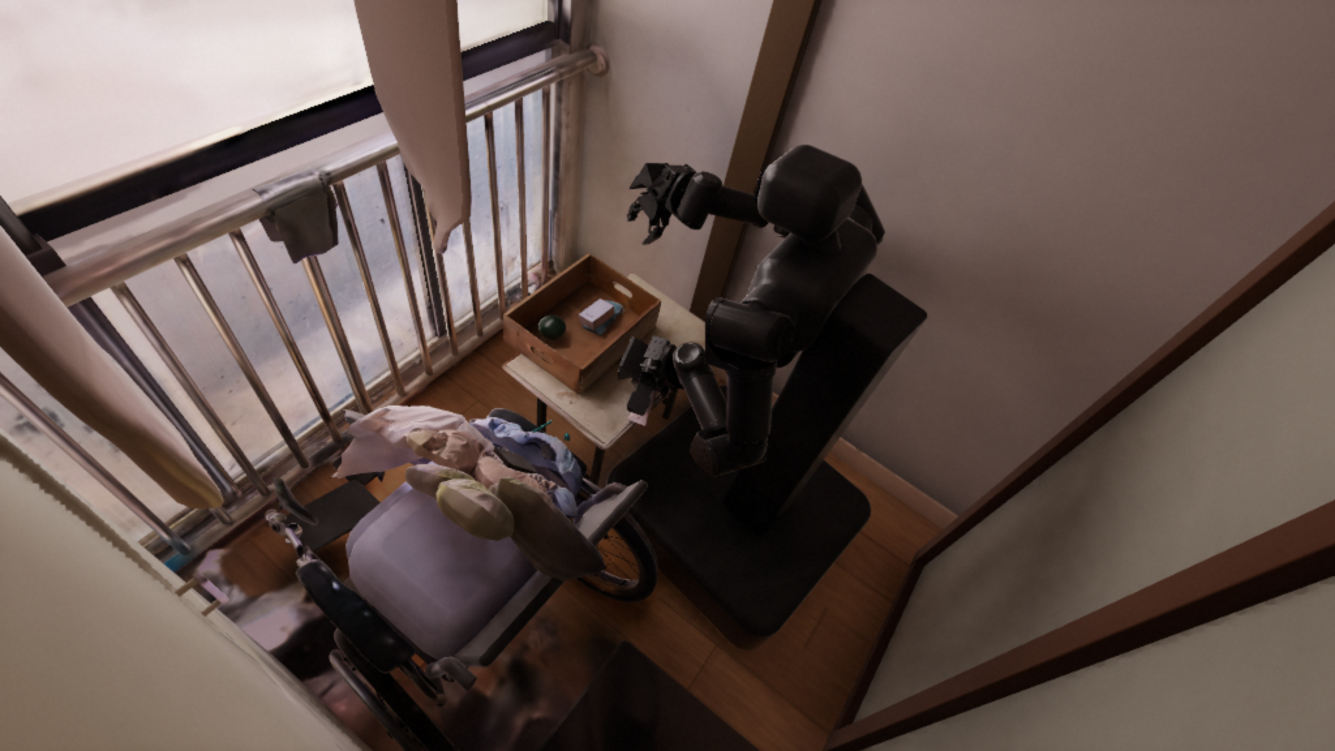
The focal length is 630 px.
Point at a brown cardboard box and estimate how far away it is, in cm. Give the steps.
Position in the image: (567, 363)
Opposite edges: (547, 282), (618, 359)
Apparent size = √((618 − 547)² + (359 − 282)²) = 105 px
True size ≈ 29.0 cm
Distance = focal length × true size ÷ apparent size = 630 × 29.0 ÷ 105 = 174.0 cm
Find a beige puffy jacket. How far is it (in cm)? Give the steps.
Position in the image: (460, 443)
Opposite edges: (413, 432), (480, 460)
Apparent size = √((480 − 413)² + (460 − 432)²) = 73 px
True size ≈ 13.0 cm
Distance = focal length × true size ÷ apparent size = 630 × 13.0 ÷ 73 = 112.2 cm
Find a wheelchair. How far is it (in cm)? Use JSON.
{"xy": [369, 646], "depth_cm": 108.1}
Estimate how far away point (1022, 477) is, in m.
1.567
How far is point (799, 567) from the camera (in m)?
1.689
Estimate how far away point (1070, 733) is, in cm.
81.8
